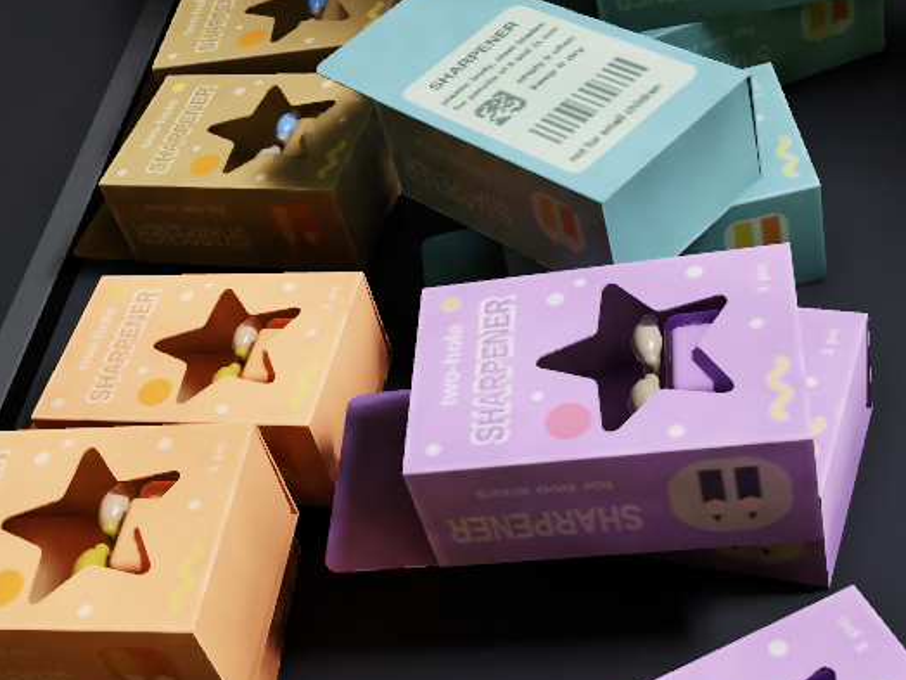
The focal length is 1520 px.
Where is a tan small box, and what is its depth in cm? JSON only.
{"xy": [232, 192], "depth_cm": 42.2}
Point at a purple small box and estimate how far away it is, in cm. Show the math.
Pixel: (427, 469)
Edge pixels: (547, 273), (575, 557)
Size in the image = √((575 − 547)² + (557 − 273)²) = 285 px
True size ≈ 5.9 cm
Distance = focal length × true size ÷ size in the image = 1520 × 5.9 ÷ 285 = 31.5 cm
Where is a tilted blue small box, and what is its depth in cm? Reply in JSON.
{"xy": [626, 154], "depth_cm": 33.5}
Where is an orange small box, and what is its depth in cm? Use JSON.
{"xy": [149, 556], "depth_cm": 29.4}
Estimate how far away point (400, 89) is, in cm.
37.6
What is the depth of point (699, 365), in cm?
29.1
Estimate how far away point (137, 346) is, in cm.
38.6
